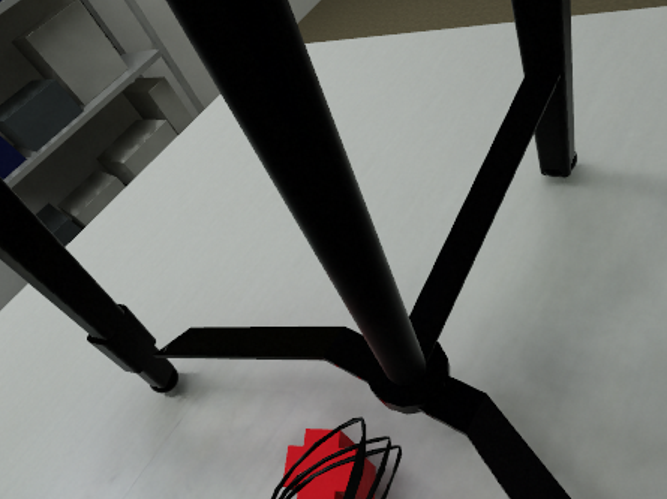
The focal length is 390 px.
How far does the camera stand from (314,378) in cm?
27.9

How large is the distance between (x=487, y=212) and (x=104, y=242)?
1.606ft

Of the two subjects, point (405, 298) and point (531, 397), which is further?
point (405, 298)

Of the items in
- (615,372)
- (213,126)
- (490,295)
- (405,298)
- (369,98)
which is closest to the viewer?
(615,372)

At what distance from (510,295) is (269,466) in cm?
19.7

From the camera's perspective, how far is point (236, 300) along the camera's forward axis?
0.35m

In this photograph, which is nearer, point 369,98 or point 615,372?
point 615,372

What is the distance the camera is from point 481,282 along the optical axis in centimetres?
28.6

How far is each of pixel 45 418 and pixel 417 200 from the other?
1.314 feet

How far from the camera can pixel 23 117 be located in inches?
59.07

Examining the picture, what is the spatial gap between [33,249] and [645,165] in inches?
15.10

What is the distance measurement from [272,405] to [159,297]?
0.19 metres

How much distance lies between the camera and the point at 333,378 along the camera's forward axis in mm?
274

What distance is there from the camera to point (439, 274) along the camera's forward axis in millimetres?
201

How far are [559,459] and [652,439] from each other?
0.04 metres

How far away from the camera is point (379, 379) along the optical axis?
18.9cm

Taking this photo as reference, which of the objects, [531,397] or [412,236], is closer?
[531,397]

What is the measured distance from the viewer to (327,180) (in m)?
0.10

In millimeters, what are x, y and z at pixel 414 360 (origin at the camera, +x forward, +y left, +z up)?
(169, -34, -48)

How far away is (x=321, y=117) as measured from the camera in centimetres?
8.7

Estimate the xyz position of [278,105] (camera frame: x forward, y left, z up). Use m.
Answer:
(0.079, 0.011, 0.028)

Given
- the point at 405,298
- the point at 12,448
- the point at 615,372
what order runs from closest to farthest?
the point at 615,372, the point at 405,298, the point at 12,448

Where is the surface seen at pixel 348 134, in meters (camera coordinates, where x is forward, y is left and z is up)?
(0.464, -0.015, 0.130)
